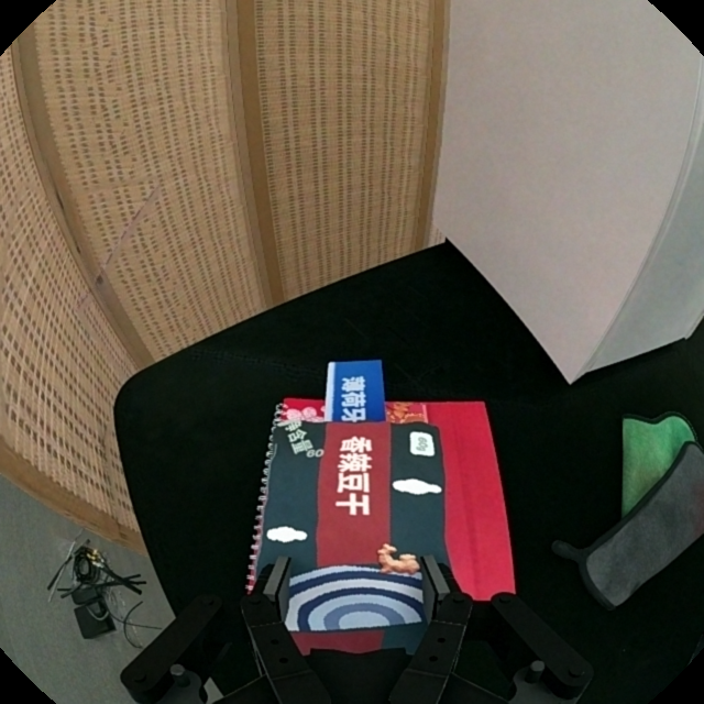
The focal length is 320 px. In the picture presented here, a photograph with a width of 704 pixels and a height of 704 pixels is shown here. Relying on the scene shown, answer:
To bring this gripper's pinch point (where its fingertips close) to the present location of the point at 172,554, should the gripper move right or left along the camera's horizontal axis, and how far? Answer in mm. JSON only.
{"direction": "left", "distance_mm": 152}

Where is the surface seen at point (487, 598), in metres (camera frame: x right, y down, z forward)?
(0.103, 0.188, 0.174)

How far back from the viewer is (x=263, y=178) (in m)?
0.732

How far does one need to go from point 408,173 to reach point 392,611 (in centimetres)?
113.2

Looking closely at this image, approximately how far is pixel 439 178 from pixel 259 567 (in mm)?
548

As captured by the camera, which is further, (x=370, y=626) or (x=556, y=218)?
(x=556, y=218)

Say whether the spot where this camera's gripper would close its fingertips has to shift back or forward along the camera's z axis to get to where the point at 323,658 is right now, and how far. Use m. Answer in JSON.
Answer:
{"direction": "back", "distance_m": 0.069}

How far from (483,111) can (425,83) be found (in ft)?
2.326

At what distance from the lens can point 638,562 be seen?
15.2 centimetres

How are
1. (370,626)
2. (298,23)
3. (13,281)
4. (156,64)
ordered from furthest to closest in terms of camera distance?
(298,23) > (156,64) > (13,281) > (370,626)

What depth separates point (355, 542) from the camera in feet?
0.449

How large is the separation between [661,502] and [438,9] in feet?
4.170

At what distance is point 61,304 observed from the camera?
13.31 inches

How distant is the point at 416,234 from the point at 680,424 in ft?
3.565

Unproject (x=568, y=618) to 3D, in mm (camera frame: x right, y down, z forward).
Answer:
(178, 220, 150)

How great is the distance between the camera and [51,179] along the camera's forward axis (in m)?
0.300

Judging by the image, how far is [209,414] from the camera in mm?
298

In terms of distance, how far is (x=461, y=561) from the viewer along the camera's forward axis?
19.8 cm

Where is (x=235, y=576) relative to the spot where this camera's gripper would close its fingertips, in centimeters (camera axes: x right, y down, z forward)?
(-9.2, 6.2, 5.7)

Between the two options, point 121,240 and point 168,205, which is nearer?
point 121,240

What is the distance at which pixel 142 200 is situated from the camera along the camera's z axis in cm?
49.1

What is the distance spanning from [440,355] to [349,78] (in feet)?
2.654

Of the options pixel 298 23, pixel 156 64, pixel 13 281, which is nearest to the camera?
pixel 13 281

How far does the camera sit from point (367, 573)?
12.6 centimetres

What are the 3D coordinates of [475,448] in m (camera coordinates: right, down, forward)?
(0.114, 0.089, 0.268)

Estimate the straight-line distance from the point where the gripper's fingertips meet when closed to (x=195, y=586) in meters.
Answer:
0.153

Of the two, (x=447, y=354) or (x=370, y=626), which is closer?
(x=370, y=626)
